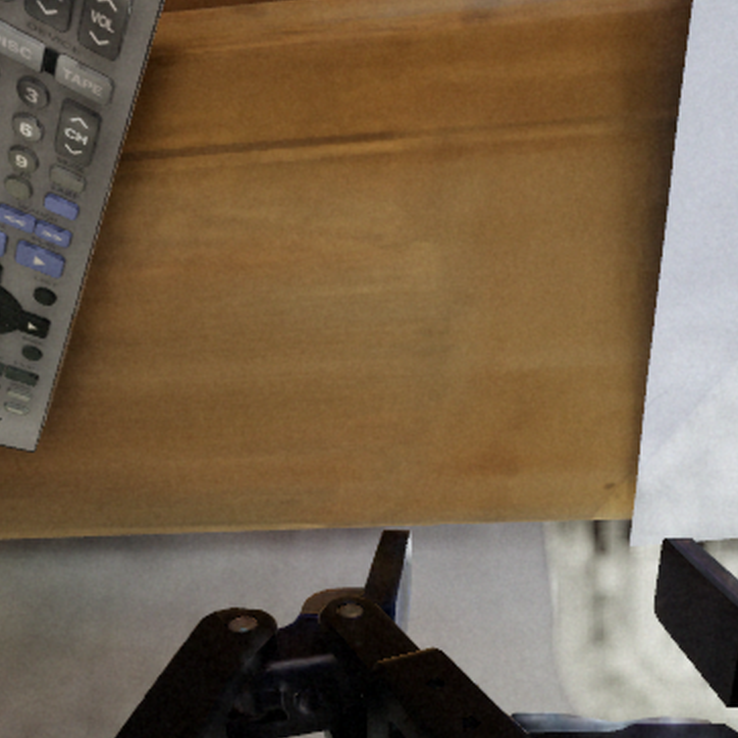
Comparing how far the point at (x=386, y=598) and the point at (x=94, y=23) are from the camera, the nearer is the point at (x=386, y=598).
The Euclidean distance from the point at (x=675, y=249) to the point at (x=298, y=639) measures one hundred fifty-one millimetres.
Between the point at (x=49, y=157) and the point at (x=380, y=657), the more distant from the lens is the point at (x=49, y=157).
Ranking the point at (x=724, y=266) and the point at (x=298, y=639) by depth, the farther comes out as the point at (x=724, y=266).
